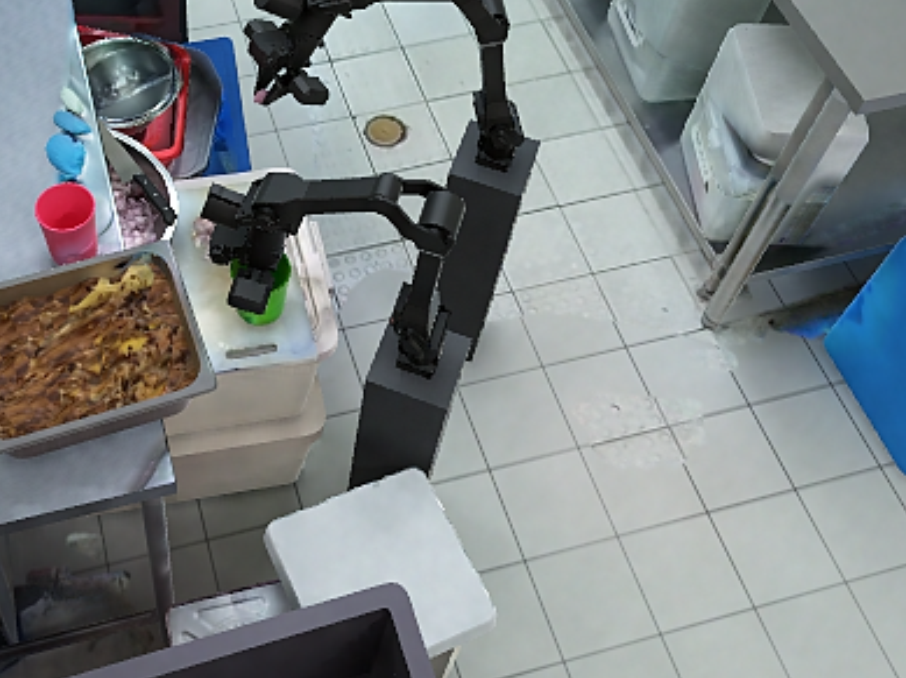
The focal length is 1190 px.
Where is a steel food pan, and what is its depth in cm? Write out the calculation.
Position in the image: (152, 252)
Edges: (57, 268), (101, 437)
Span in pixels = √((101 - 57)² + (437 - 268)²) = 175 px
Real span ≈ 24.8 cm
Depth = focal length × real span / span in pixels = 1190 × 24.8 / 175 = 168.6 cm
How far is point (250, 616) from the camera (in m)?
1.985
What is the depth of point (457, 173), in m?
2.194
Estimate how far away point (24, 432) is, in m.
1.580
